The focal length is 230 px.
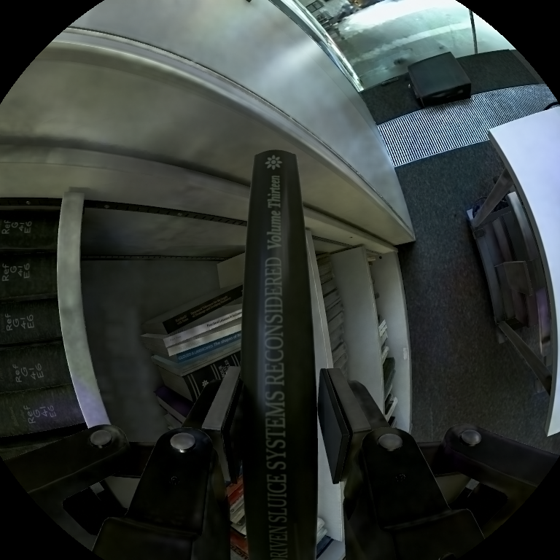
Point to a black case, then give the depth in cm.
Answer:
(450, 85), 60.2 cm

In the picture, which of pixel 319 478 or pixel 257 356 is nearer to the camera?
pixel 257 356

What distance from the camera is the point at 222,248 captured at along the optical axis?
50.1 cm

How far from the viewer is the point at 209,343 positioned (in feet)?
1.271

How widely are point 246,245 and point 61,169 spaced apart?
197 mm

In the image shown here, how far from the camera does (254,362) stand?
0.217ft

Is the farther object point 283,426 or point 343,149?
point 343,149

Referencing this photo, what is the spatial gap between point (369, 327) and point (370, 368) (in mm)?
145

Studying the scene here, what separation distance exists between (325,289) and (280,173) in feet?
2.027

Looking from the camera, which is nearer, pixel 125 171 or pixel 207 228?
pixel 125 171

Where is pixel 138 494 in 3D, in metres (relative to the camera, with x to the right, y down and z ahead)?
(-0.022, 0.033, 0.019)

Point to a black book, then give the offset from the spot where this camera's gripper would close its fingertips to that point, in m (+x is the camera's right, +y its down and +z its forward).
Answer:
(270,244), offset (-0.005, -0.054, 0.003)

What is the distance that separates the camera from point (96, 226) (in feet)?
0.786

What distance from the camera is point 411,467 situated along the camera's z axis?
2.6 centimetres

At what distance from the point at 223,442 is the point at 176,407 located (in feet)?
1.267

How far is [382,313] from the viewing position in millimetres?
1019

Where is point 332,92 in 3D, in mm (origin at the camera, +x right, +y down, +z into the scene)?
(132, -470, 424)

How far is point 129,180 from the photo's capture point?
174 mm

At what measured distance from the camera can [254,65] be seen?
18.2 cm
